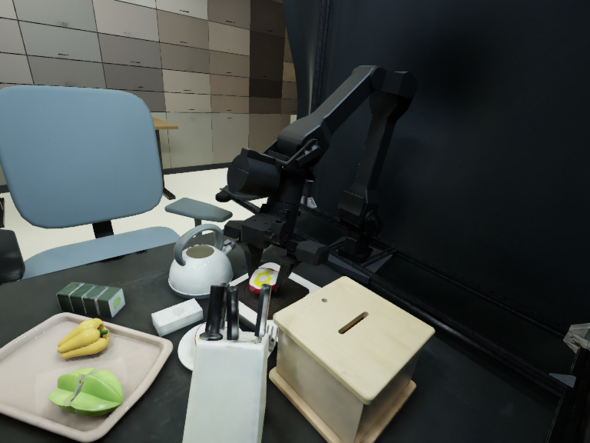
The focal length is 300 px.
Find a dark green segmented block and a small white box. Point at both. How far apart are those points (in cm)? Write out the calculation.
Dark green segmented block: at (111, 306), depth: about 49.5 cm
Small white box: at (167, 325), depth: about 47.3 cm
Difference across the image: about 10.6 cm
Depth difference = 49.5 - 47.3 = 2.2 cm
Distance = sqrt(difference across the image^2 + depth difference^2) = sqrt(10.6^2 + 2.2^2) = 10.8 cm
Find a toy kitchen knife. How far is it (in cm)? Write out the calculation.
Location: (233, 333)
Opposite edges: (233, 286), (233, 340)
Span in the image = 340 - 286 = 54 px
Actual span: about 5.5 cm
Distance from the camera = focal length * actual span / span in the image = 300 * 5.5 / 54 = 30.6 cm
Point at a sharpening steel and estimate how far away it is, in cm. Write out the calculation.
Location: (211, 316)
Opposite edges: (211, 340), (212, 285)
Span in the image = sqrt((212 - 211)^2 + (340 - 285)^2) = 55 px
Actual span: about 5.5 cm
Distance from the camera = focal length * actual span / span in the image = 300 * 5.5 / 55 = 30.0 cm
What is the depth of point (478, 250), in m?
0.64
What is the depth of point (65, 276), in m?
0.59
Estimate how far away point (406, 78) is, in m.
0.54
